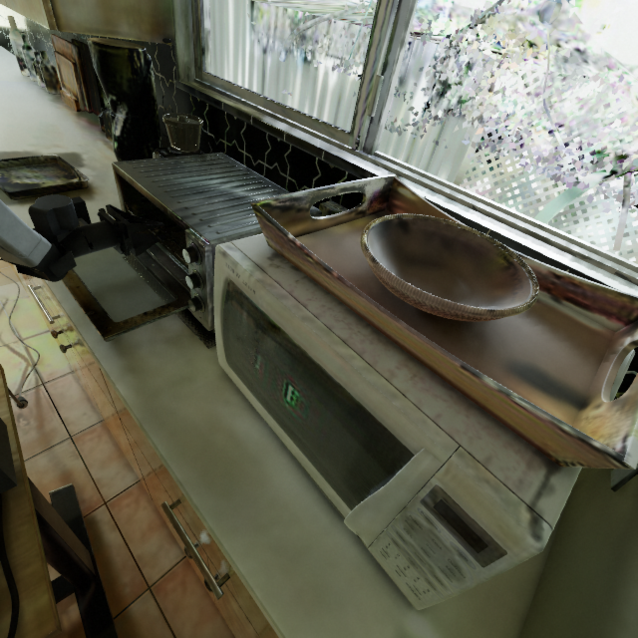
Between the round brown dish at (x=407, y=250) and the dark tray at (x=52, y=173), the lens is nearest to the round brown dish.
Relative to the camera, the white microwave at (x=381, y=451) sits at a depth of 38.6 cm.
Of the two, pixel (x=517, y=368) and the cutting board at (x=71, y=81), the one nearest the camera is pixel (x=517, y=368).
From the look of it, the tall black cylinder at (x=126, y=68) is 108.0 cm from the camera.
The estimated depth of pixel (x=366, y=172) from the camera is 82.5 cm.
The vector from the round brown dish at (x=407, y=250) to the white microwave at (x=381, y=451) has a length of 31.6 cm.
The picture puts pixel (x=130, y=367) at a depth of 68.6 cm.
